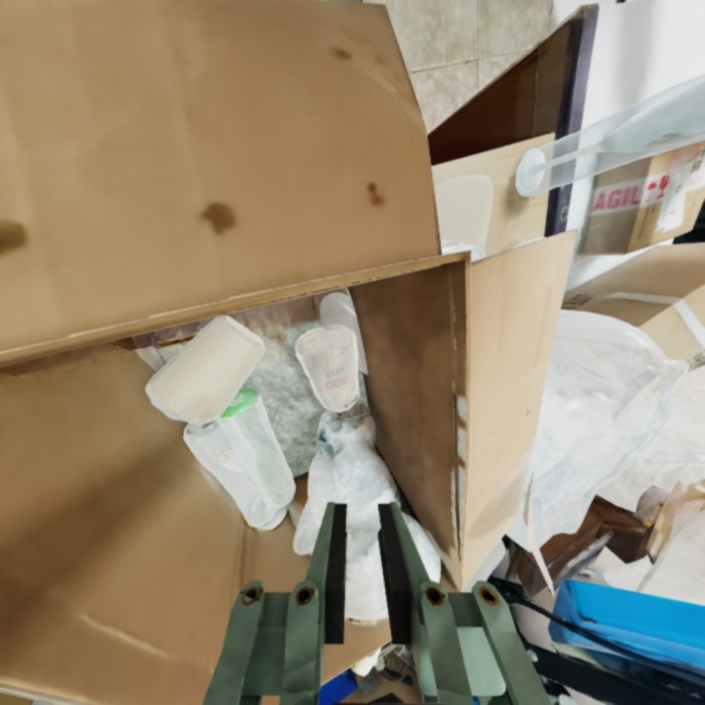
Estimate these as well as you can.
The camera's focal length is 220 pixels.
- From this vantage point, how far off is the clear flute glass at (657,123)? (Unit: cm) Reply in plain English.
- 23.0 cm or so.
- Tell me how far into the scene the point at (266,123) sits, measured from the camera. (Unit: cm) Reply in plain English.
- Around 8.5 cm.
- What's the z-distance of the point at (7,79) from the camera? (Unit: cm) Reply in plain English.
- The point at (7,79) sits about 6.8 cm away.
